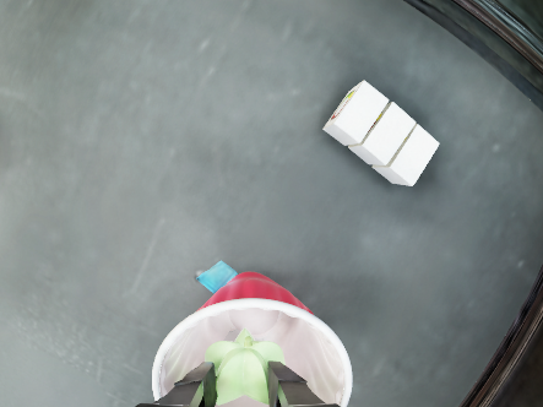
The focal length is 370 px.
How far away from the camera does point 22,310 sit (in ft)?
0.857

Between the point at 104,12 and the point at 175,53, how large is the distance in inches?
2.80

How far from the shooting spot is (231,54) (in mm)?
253

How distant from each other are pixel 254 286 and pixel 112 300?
137 mm

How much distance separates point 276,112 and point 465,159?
15.7cm

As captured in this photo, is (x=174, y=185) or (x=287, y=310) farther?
(x=174, y=185)

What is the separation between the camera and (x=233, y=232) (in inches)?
10.49

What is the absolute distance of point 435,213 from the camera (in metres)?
0.276

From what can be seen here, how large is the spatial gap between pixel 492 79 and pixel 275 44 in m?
0.186

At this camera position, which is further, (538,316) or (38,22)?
(538,316)

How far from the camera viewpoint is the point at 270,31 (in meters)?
0.253

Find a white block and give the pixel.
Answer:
[392,117]

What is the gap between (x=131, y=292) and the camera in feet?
0.873

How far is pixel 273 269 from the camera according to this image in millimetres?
271

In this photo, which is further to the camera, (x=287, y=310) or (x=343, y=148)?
(x=343, y=148)

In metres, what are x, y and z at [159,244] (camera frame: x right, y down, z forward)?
(-0.083, 0.030, 0.264)

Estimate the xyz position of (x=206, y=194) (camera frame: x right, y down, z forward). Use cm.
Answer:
(-4.7, -0.7, 26.2)

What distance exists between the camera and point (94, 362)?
0.270 meters
